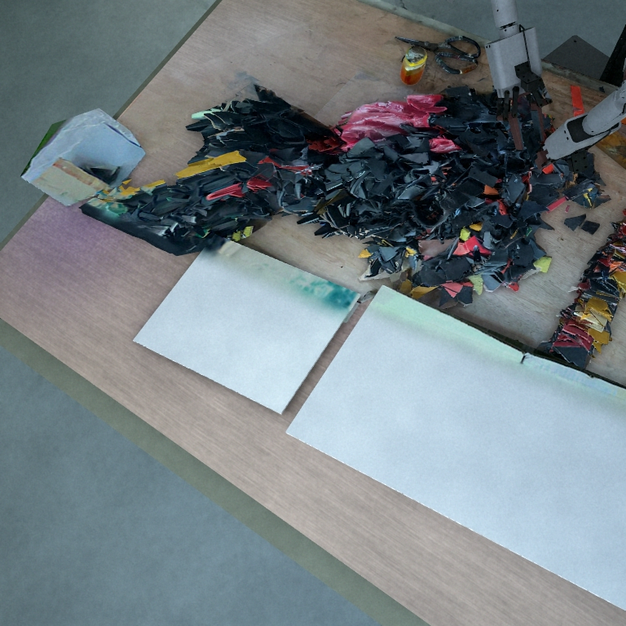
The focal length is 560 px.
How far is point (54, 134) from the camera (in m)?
1.475
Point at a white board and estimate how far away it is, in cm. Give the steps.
Position in the image: (236, 304)
Edge pixels: (215, 381), (276, 259)
Span in pixels = sqrt((276 - 215)**2 + (381 - 259)**2) = 136 px
Actual span ~ 29.7 cm
Distance = focal length * actual span / span in pixels = 560 * 29.7 / 136 = 122.3 cm
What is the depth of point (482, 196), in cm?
122.8
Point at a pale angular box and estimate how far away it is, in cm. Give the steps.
Position in the image: (99, 155)
Edge pixels: (55, 199), (113, 119)
Span in pixels = sqrt((113 - 55)**2 + (199 - 119)**2) = 99 px
Actual span ~ 26.1 cm
Distance = focal length * actual span / span in pixels = 560 * 26.1 / 99 = 147.6 cm
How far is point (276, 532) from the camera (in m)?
1.081
